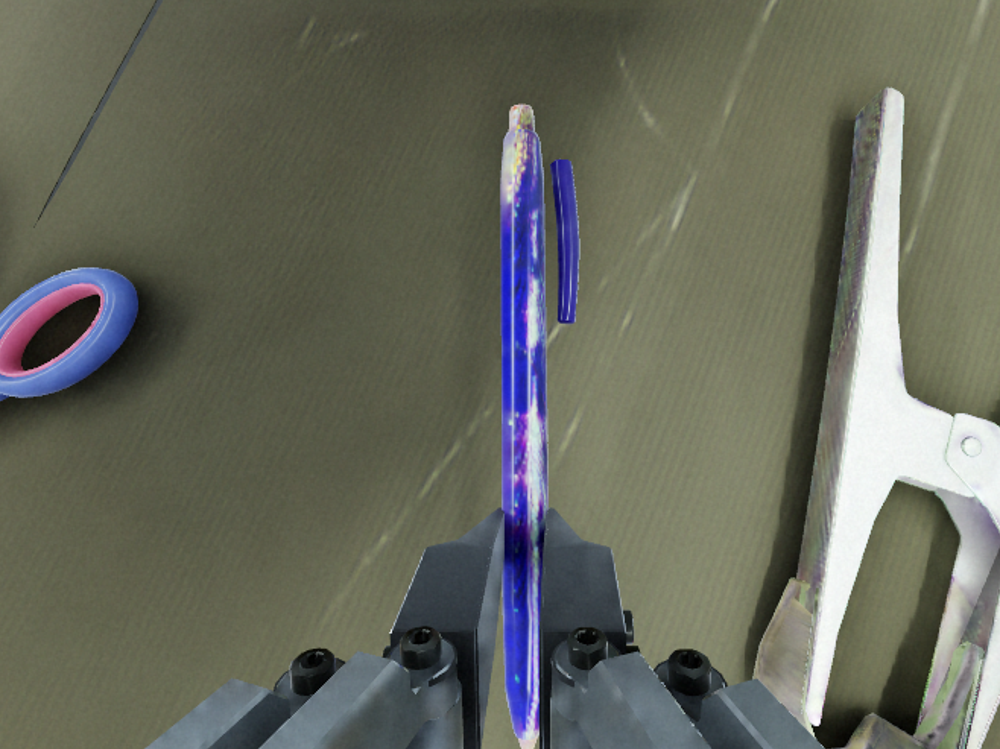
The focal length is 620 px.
Operator: From the camera, how far is the blue handled scissors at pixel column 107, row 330? Tell me briefly.
Robot: 7.7in.
Operator: In which direction and by how much should the end effector translate sideways to align with the blue handled scissors? Tell me briefly.
Robot: My estimate is 5.2in to the left.
Operator: Find how much the blue handled scissors is above or below the end effector axis, per the wrist camera. Tell me briefly.
Robot: Jog 1.4in up.
